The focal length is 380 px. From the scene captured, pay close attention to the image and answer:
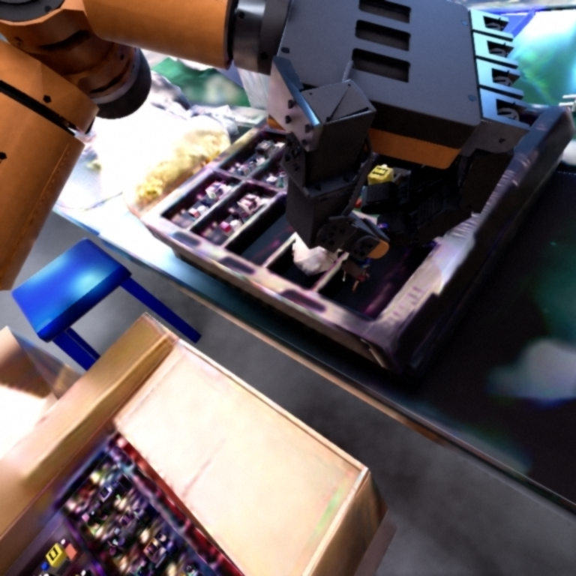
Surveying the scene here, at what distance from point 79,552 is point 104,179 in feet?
2.10

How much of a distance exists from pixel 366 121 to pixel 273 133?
1.373 ft

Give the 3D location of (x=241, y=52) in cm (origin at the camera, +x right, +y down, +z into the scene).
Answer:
(-2.8, -14.4, 23.0)

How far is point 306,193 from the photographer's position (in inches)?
7.97

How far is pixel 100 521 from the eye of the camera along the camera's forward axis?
609mm

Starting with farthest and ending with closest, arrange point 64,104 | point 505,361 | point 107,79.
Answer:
point 505,361 > point 107,79 > point 64,104

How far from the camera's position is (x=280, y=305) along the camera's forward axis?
0.38m

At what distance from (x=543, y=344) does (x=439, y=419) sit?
11.5 centimetres

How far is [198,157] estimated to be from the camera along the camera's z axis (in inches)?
24.21

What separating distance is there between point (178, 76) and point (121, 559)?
116.2 centimetres

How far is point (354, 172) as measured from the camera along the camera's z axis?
0.718 ft

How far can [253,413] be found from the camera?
61.9cm

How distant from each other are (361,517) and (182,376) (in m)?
0.38

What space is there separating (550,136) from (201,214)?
404 mm

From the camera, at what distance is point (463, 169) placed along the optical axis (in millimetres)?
246

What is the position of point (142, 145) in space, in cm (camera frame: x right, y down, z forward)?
(-28.9, -28.3, 74.9)

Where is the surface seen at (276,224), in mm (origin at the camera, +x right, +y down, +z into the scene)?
(-14, -77, 458)

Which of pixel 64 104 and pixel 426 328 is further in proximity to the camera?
pixel 426 328

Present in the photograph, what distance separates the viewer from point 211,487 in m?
0.56

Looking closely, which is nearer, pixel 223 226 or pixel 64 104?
pixel 64 104

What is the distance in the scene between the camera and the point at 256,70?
243mm

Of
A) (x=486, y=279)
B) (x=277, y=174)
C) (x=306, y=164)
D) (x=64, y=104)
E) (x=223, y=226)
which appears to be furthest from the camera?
(x=277, y=174)

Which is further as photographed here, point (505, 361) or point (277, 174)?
point (277, 174)
